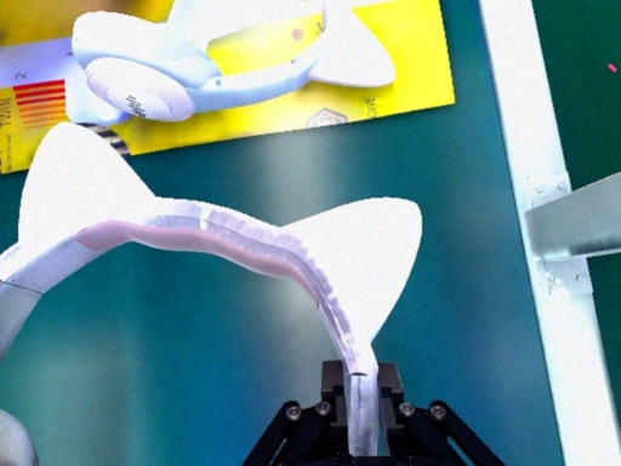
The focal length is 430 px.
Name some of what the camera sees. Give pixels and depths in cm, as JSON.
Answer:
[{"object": "white cat ear headphones", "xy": [92, 191], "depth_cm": 18.2}]

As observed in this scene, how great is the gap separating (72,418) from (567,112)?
1.415ft

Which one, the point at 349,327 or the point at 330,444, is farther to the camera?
the point at 349,327

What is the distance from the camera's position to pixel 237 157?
33.1 cm

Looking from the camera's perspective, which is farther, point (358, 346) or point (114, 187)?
point (114, 187)

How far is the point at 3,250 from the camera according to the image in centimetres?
32.7

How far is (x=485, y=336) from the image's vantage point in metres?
0.307

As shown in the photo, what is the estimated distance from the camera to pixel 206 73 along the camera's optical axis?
277mm

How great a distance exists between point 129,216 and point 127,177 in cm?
2.2

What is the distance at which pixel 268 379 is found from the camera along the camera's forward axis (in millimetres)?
307

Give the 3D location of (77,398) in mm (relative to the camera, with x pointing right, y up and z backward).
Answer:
(-167, -119, -309)

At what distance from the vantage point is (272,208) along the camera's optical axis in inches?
12.79

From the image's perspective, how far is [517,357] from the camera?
11.98 inches

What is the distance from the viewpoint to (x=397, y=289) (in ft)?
0.573

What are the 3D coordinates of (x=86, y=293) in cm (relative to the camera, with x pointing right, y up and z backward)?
(-16.6, -4.4, -32.0)

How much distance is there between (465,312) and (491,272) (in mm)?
35

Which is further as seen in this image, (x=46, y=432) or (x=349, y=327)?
(x=46, y=432)

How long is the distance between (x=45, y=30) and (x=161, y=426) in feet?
1.056
